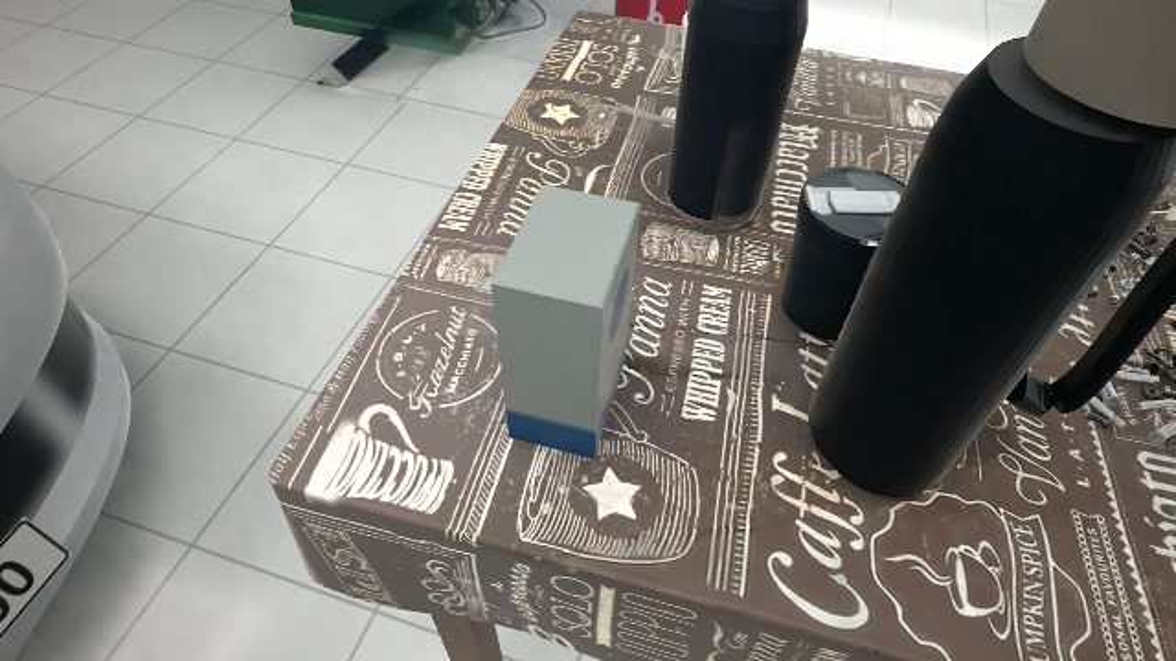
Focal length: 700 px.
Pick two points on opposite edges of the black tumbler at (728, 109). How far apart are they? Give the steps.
Real span ≈ 8.2 cm
Edges: (678, 103), (782, 116)
Span in the image = √((782 - 678)² + (116 - 103)²) = 105 px
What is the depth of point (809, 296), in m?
0.509
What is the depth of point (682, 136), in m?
0.570
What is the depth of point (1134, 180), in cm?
26.2
